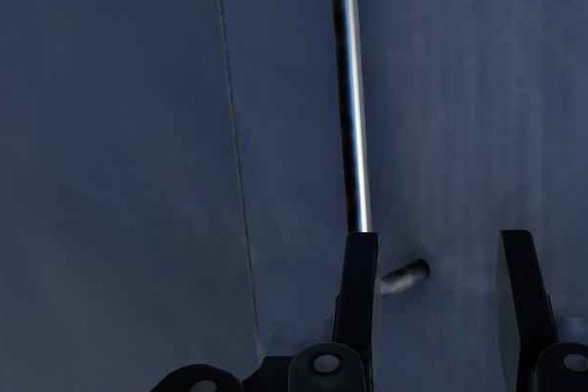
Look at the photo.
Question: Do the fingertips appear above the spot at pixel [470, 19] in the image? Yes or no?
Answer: No.

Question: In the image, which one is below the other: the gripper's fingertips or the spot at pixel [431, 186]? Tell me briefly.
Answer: The gripper's fingertips appear below the spot at pixel [431, 186] in the image.

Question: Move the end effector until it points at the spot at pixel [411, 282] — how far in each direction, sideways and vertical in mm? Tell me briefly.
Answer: Move the gripper 6 millimetres left and 34 millimetres down.

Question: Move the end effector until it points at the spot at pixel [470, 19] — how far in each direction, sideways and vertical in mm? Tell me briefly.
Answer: Move the gripper 9 millimetres right and 38 millimetres up.

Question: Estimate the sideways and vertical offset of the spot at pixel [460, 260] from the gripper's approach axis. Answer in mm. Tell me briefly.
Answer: You'd move 8 millimetres right and 27 millimetres down.

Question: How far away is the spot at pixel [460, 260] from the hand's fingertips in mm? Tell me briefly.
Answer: approx 50 millimetres

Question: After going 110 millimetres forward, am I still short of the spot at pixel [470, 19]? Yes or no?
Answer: no

